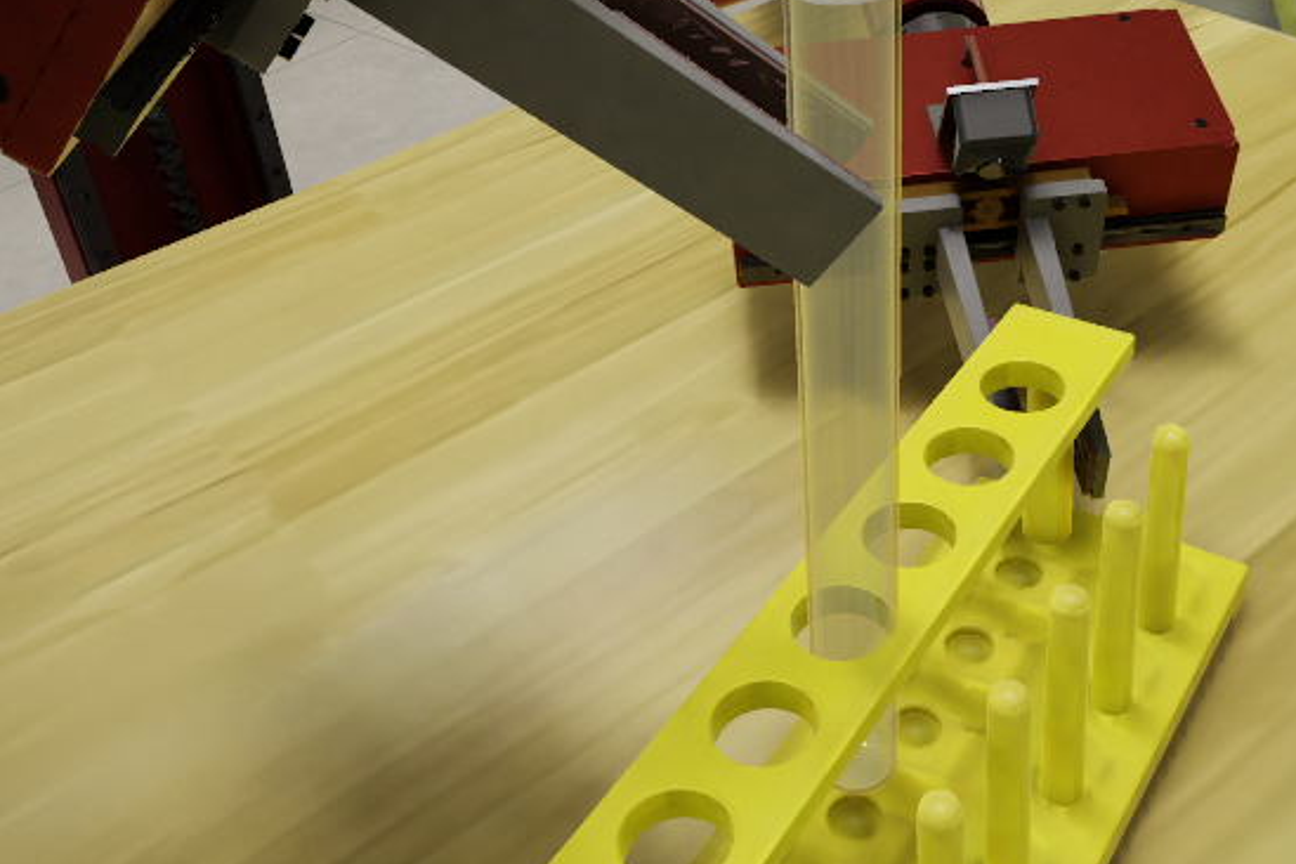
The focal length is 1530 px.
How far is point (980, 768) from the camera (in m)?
0.38
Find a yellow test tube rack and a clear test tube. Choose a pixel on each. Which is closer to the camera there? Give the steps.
Yellow test tube rack: at (1049, 732), depth ≈ 35.5 cm
Clear test tube: at (860, 364), depth ≈ 28.2 cm
Compare the depths: 28.2 < 35.5
Closer to the camera: clear test tube
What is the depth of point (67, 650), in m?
0.45
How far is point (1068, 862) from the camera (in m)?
0.35
